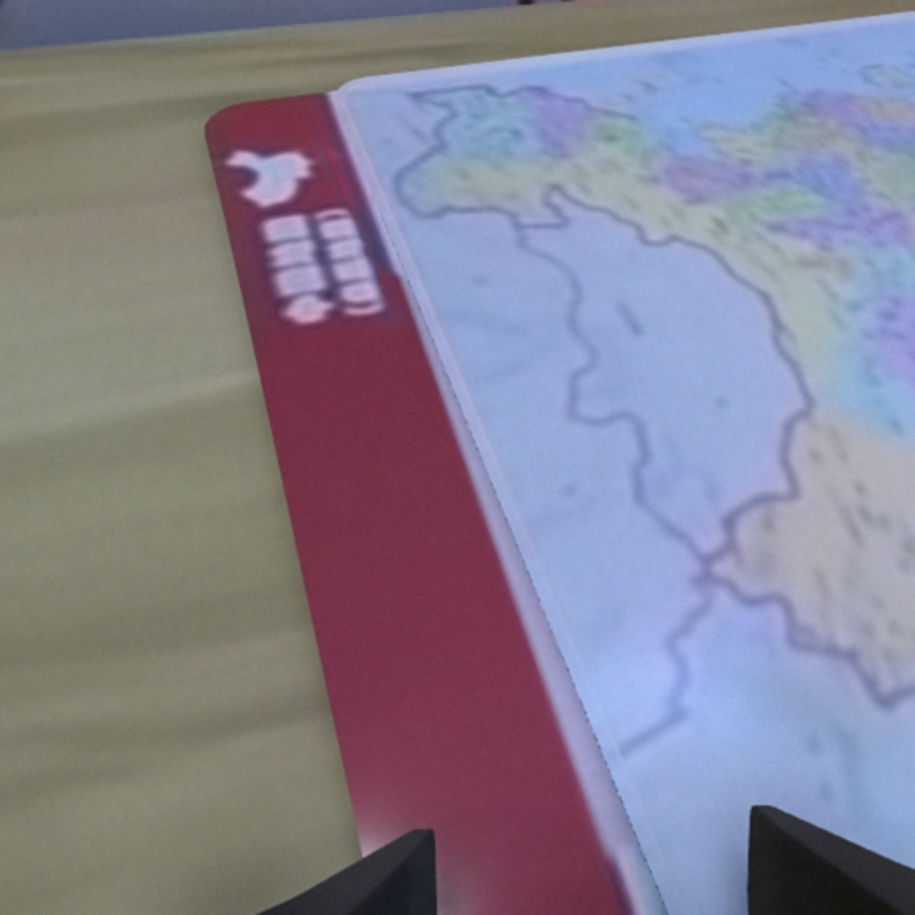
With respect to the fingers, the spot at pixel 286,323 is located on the left.
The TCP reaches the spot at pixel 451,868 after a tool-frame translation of 2.0 centimetres to the left, 0.8 centimetres down and 1.1 centimetres forward.
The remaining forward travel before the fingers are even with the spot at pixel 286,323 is 8.9 centimetres.
